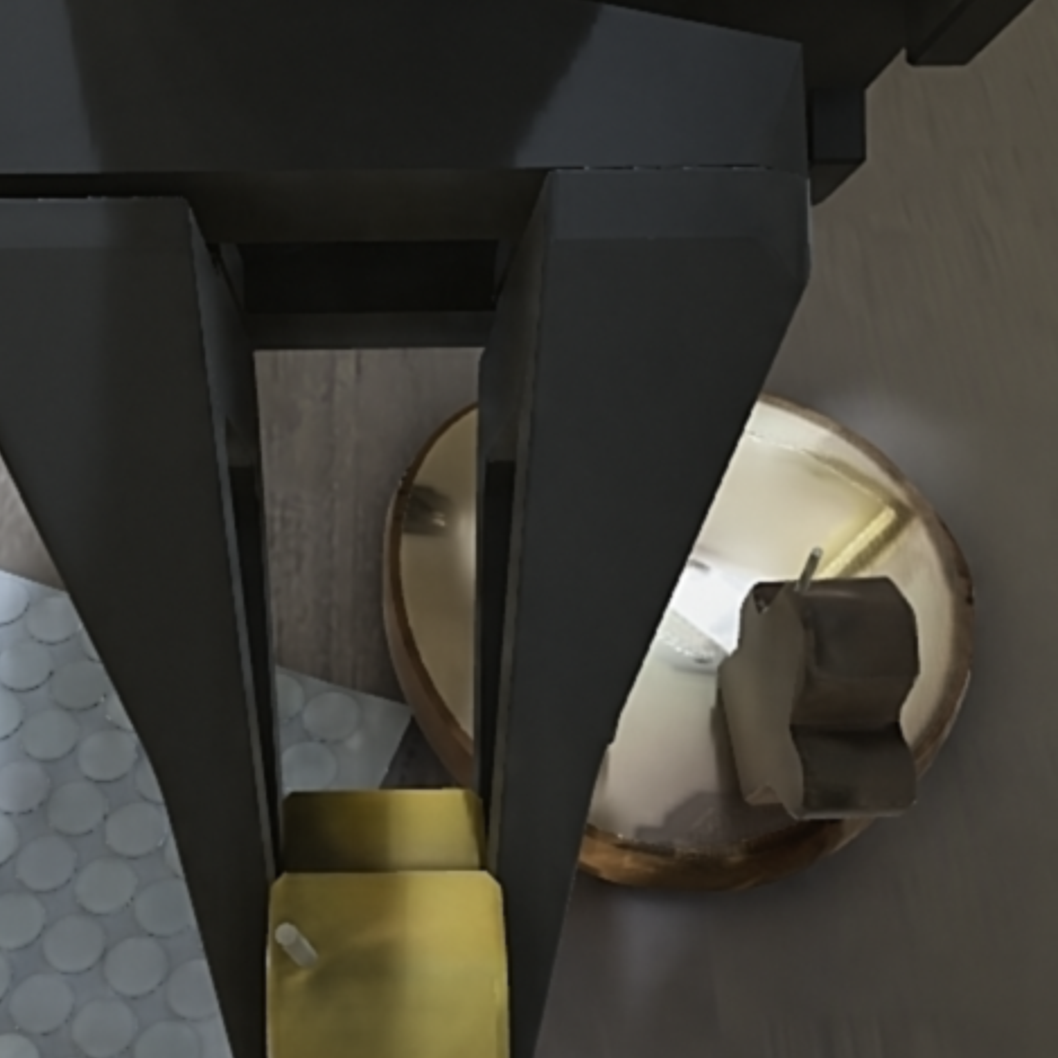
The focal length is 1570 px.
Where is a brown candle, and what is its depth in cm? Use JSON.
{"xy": [797, 646], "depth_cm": 22.6}
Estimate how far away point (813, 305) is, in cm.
34.2
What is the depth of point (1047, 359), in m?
0.34
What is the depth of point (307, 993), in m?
0.12
